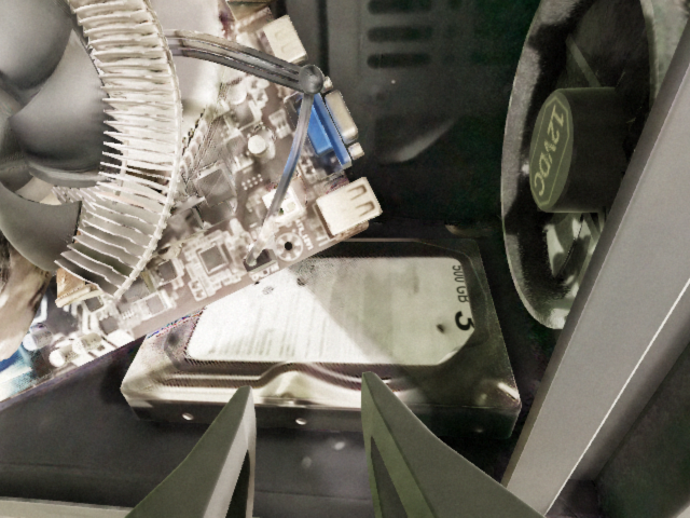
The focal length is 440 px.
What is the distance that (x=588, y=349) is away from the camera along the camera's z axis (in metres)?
0.086

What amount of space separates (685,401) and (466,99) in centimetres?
16.9

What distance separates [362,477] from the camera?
0.496ft

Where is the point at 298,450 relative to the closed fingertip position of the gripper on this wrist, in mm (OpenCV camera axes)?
(-7, 34, 47)

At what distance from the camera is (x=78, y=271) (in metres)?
0.106

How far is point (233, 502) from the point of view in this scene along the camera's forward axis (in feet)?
0.308

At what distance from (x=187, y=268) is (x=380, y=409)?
0.111 metres

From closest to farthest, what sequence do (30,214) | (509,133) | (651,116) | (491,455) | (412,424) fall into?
(651,116), (412,424), (30,214), (491,455), (509,133)

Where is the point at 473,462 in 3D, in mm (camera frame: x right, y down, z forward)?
(44, 70, 154)

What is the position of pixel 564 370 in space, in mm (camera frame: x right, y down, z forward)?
(44, 23, 91)

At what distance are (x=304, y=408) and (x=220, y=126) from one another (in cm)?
10.9

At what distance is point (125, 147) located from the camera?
10.1cm

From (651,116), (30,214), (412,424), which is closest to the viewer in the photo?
(651,116)

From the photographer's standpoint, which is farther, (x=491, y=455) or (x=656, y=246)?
(x=491, y=455)

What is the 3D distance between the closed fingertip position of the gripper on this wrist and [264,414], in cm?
5.6

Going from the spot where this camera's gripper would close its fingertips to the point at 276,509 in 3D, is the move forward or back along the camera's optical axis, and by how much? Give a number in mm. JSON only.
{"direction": "forward", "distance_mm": 32}

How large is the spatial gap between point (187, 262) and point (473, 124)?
0.534ft

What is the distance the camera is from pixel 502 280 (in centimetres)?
22.3

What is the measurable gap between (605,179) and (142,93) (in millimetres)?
133

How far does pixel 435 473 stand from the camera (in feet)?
0.217

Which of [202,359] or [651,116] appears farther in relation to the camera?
[202,359]

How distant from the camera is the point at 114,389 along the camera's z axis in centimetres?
18.1

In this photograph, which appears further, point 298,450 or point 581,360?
point 298,450

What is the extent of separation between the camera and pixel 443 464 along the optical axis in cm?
6.8

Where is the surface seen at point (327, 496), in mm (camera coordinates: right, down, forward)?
(-6, 79, 146)

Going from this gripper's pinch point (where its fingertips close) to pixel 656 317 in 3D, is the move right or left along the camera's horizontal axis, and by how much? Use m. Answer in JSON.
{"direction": "right", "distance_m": 0.065}

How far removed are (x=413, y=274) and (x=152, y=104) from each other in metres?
0.127
